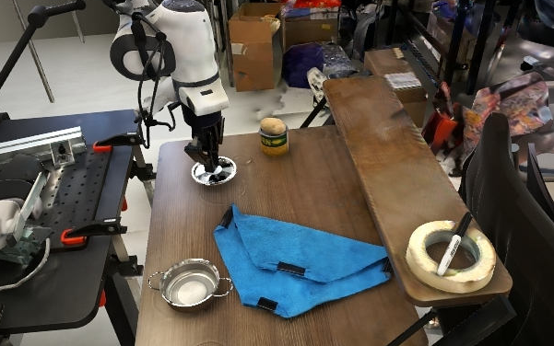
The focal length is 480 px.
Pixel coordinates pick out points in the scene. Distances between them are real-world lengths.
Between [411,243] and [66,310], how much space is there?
20.47 inches

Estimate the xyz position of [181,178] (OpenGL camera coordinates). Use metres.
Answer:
(-0.211, -0.013, -1.062)

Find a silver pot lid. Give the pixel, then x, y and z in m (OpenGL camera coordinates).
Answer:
[229, 166], at (-0.103, 0.015, -1.054)

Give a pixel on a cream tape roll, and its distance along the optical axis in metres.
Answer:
(437, 233), 0.701 metres

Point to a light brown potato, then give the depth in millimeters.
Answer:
(271, 122), 1077 millimeters

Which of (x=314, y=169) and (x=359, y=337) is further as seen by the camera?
(x=314, y=169)

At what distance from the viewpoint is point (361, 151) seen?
35.36 inches

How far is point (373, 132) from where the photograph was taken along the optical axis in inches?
37.29

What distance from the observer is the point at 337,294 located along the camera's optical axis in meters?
0.80

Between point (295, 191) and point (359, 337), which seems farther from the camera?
point (295, 191)

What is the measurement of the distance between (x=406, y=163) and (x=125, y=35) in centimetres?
53.3

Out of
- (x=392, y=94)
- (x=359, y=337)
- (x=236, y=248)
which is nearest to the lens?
(x=359, y=337)

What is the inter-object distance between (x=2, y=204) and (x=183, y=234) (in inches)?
12.23

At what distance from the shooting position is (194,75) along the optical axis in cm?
85.8

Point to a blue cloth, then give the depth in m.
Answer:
[288,287], 0.819 m

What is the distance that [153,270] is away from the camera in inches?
34.01

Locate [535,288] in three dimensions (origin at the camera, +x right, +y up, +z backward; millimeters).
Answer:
(425, -190, -794)

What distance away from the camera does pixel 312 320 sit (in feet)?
2.52

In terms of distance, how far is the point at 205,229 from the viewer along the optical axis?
0.94 metres

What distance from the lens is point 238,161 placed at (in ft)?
3.62

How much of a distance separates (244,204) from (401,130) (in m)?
0.35
